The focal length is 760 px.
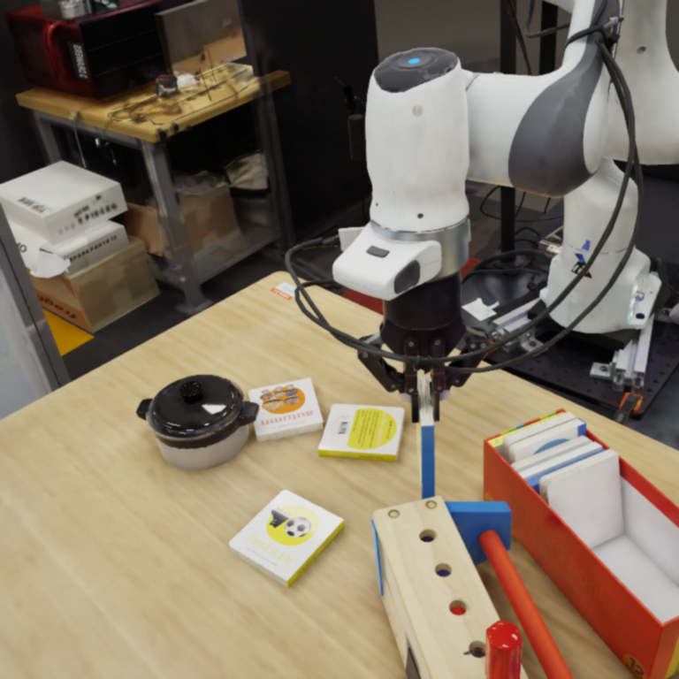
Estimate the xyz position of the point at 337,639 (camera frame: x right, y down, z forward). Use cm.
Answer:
(-0.2, 29.7, 75.6)

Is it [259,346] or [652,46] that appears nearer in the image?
[652,46]

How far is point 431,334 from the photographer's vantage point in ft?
2.412

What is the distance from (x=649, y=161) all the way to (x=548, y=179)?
1.669 ft

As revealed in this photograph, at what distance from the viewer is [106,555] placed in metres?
0.872

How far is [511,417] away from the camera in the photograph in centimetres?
99.8

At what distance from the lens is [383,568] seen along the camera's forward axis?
0.739 m

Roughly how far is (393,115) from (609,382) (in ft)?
2.569

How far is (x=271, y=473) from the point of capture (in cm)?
95.6

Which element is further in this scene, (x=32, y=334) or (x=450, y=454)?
(x=32, y=334)

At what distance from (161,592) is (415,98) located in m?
0.572

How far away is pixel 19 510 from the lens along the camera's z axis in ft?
3.097

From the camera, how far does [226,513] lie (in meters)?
0.908

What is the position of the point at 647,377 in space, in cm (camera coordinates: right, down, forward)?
(49.7, 6.2, 123.2)

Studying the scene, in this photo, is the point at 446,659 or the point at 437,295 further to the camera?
the point at 437,295

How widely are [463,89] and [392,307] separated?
0.657 feet

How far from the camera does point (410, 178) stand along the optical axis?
620 millimetres
